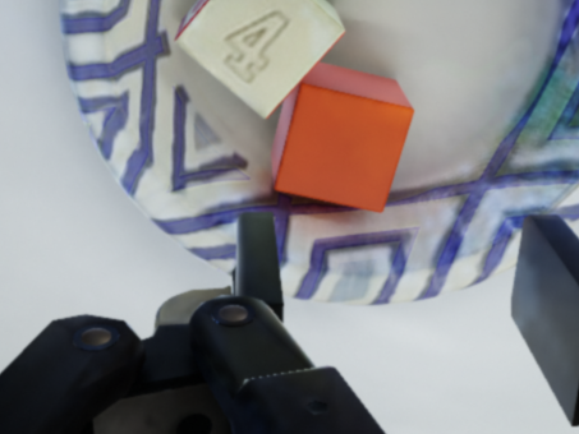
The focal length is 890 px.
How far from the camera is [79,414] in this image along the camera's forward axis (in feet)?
0.341

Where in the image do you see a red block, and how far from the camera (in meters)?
[339, 123], 0.228 meters

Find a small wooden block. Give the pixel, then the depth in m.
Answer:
[263,13], 0.216 m

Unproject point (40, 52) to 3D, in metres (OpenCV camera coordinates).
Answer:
(-0.070, -0.046, 0.250)

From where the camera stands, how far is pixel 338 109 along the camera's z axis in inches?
8.91

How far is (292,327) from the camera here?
288mm

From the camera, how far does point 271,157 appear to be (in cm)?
25.5

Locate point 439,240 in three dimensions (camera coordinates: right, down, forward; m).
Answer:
(0.040, 0.006, 0.243)

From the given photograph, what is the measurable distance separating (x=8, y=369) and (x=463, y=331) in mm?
206

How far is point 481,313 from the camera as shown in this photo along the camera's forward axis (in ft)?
0.946

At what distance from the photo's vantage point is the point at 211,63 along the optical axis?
22.0cm

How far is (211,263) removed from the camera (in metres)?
0.236

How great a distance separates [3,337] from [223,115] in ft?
0.344

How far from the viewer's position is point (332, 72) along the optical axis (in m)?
0.243
